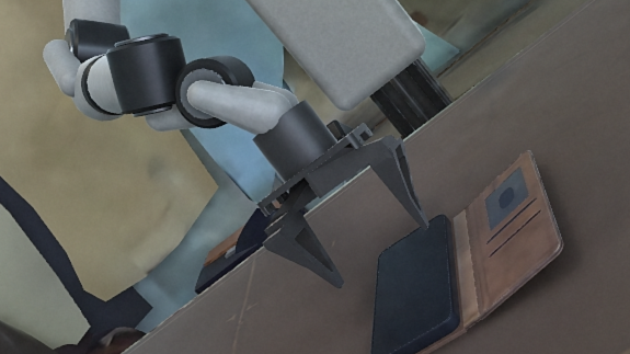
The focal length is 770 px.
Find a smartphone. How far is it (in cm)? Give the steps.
Location: (503, 242)
Edges: (372, 327), (549, 203)
Size in the image = sqrt((549 - 372)^2 + (327 - 203)^2) = 216 px
Real size ≈ 17.5 cm
Distance from the camera = focal length * real size / size in the image = 770 * 17.5 / 216 = 62.4 cm
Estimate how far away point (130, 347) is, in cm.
110.1
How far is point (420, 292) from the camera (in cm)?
62.3
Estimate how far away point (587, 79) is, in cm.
75.6
